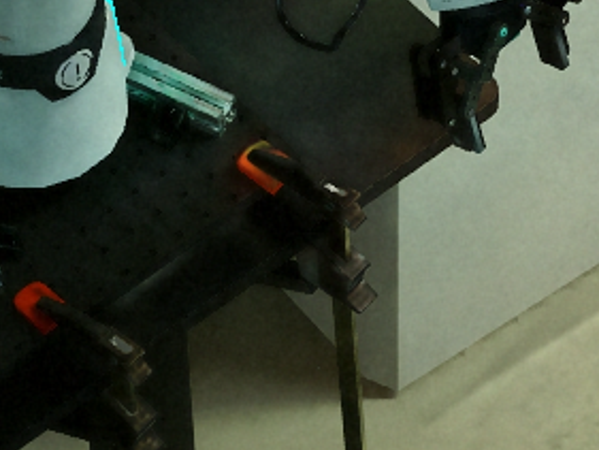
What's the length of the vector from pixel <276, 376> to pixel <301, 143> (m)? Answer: 0.96 metres
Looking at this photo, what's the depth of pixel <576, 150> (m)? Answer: 5.57 metres
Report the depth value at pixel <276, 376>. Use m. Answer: 5.69 metres
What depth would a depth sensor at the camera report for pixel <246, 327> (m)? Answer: 5.72 metres
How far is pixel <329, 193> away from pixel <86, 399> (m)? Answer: 0.23 metres
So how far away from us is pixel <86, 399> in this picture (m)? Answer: 4.63 metres
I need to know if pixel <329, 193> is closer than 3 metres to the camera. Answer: no
